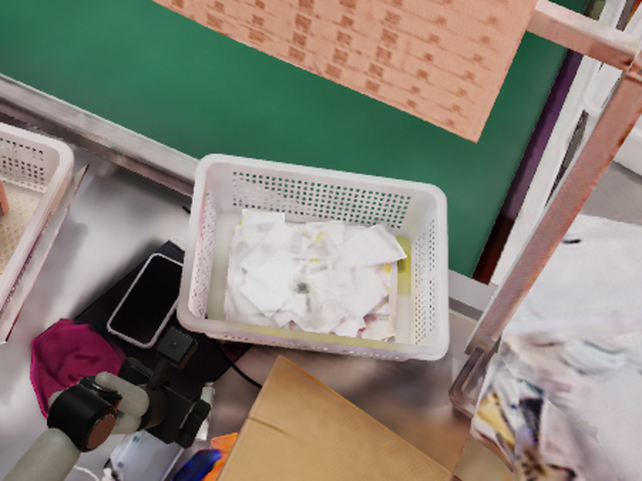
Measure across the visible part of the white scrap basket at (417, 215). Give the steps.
Physical span ≈ 40.2 cm
Opposite edges: (186, 241), (448, 278)
Apparent span = √((448 − 186)² + (278 − 241)²) = 265 px
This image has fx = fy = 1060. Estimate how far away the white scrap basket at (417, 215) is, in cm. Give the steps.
Distance = focal length × physical span ÷ apparent span = 1060 × 40.2 ÷ 265 = 160.8 cm
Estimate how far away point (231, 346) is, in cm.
164.5
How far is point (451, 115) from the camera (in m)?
1.24
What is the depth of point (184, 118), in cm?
187.6
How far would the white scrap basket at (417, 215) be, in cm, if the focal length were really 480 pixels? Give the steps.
Distance = focal length × physical span ÷ apparent span = 480 × 40.2 ÷ 265 = 72.8 cm
